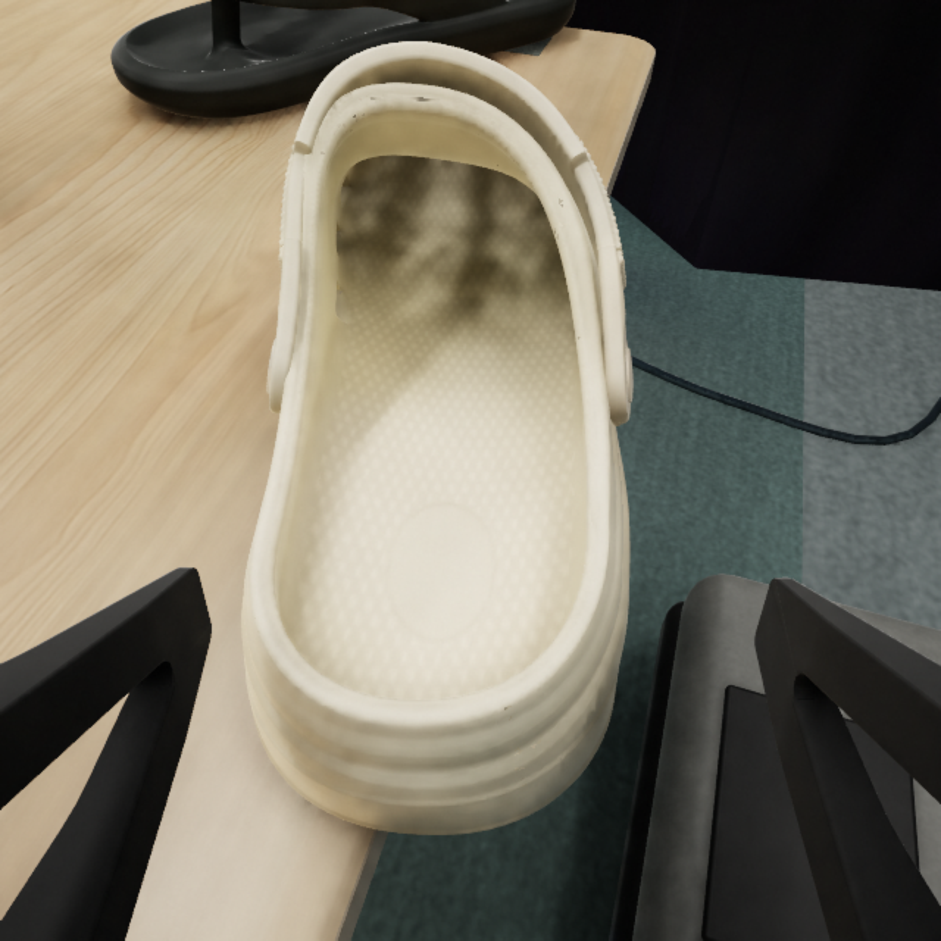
Question: Estimate the straight-line distance from the gripper tips to point (x=490, y=37). Roughly is fine.
Answer: 0.42 meters

Question: The cream clog seen at (x=378, y=632) on the left side of the tool?
Answer: yes

Question: Are my finger tips less than 0.05 meters off from point (x=419, y=377)?
Answer: no

Question: Suppose you drive the end effector forward by 0.011 meters. Would you still come up short of the cream clog seen at (x=378, y=632)?
Answer: yes

Question: I need to center on point (x=427, y=524). Shift left or right?
Answer: left

